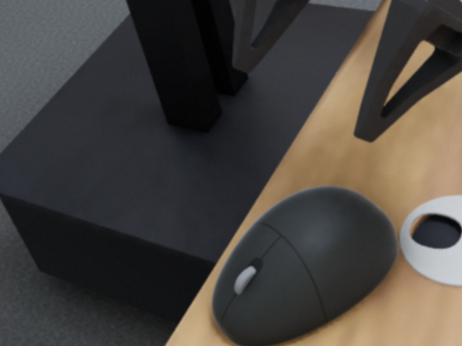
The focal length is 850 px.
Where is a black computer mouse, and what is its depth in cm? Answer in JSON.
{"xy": [292, 264], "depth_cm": 47.3}
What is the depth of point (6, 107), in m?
2.033
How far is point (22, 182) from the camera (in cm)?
141.3
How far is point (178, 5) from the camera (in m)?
1.253
